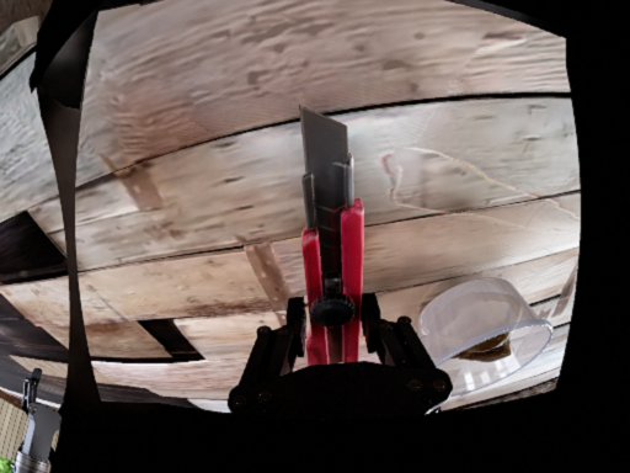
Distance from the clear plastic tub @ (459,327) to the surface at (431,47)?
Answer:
171 millimetres
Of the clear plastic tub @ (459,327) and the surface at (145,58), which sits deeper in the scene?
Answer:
the clear plastic tub @ (459,327)
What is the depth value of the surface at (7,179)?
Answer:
135 millimetres
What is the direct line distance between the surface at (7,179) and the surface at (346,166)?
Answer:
212 millimetres
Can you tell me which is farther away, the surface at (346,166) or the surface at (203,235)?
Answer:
the surface at (203,235)
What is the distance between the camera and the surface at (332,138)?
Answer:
116 millimetres
